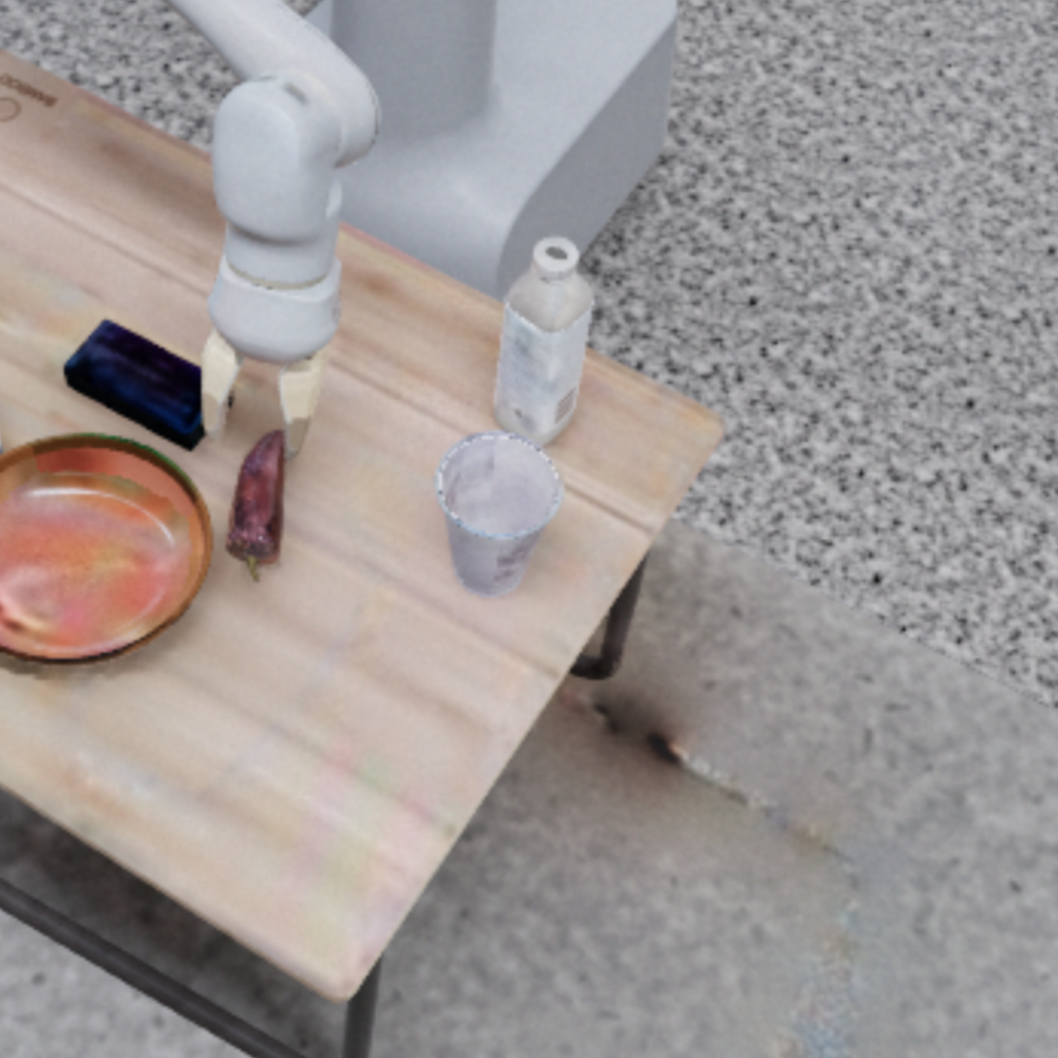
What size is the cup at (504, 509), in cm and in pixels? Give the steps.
Physical span ≈ 12.4 cm
Endpoints: (487, 433), (521, 580)
Apparent span = √((521 - 487)² + (580 - 433)²) = 151 px
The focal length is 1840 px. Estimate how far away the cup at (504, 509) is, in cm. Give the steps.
Distance = focal length · physical span / apparent span = 1840 · 12.4 / 151 = 151.1 cm
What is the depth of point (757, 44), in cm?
253.7
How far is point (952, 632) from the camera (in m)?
2.028
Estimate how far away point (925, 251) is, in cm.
234.5
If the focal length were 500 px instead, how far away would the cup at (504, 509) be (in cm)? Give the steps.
Distance = focal length · physical span / apparent span = 500 · 12.4 / 151 = 41.1 cm
